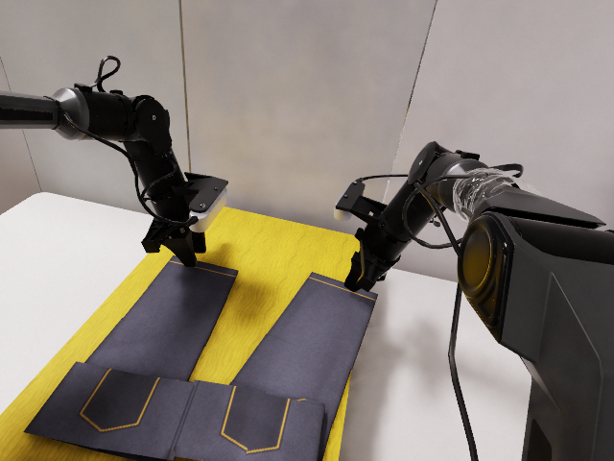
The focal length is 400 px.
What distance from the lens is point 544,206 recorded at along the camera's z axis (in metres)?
0.28

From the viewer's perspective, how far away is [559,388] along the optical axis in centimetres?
20.1

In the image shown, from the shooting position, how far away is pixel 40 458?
15.44 inches

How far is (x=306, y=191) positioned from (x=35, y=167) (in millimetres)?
637

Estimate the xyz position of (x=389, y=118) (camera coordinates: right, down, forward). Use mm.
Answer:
(145, -196, 694)

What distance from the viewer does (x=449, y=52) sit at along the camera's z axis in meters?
0.62

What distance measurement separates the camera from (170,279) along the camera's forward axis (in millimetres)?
610

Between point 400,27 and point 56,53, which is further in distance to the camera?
point 56,53

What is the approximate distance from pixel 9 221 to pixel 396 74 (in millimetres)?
818

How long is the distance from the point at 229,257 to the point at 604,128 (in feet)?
2.16

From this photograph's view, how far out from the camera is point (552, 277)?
0.21 metres

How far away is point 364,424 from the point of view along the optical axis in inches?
21.68

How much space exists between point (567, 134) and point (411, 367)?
46.7 centimetres

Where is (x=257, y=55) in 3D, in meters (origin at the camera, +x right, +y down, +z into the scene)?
(-0.084, -0.297, 0.672)

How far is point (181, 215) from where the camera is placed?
572 millimetres

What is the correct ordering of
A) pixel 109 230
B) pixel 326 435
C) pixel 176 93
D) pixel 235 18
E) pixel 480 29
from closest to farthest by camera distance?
pixel 326 435, pixel 480 29, pixel 235 18, pixel 176 93, pixel 109 230

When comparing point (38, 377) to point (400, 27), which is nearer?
point (38, 377)
